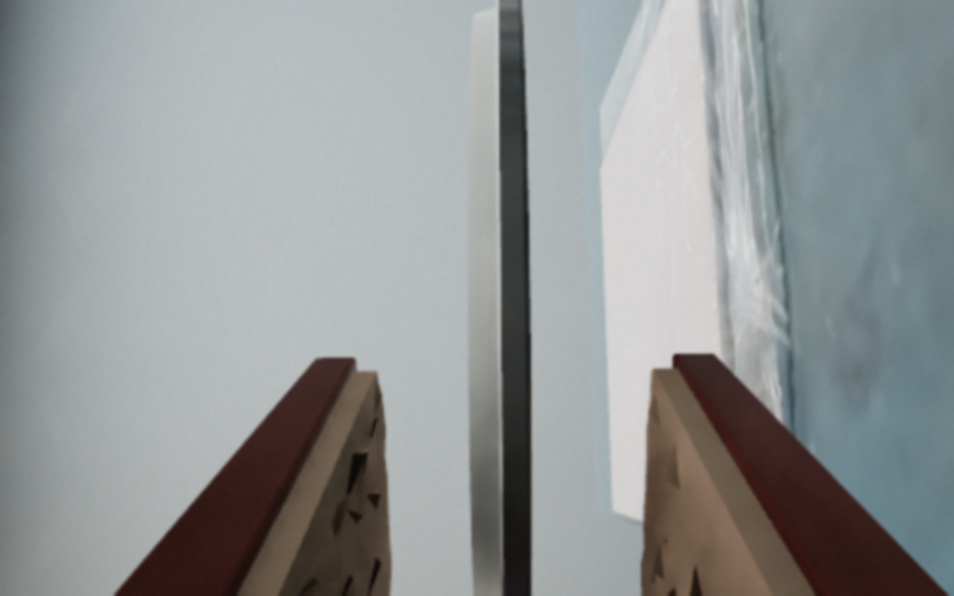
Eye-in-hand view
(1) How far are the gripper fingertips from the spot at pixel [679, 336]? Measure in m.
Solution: about 0.35 m
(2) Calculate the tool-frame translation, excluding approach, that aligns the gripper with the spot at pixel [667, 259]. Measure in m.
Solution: right 0.08 m; down 0.05 m
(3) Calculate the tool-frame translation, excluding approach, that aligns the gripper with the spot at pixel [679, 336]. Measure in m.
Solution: right 0.09 m; down 0.09 m
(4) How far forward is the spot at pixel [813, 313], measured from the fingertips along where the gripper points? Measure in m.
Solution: about 0.18 m
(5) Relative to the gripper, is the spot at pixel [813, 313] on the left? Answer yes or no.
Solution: no
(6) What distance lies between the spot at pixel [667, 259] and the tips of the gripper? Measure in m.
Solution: about 0.37 m
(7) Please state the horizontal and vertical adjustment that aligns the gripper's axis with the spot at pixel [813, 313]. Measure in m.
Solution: right 0.09 m; down 0.03 m
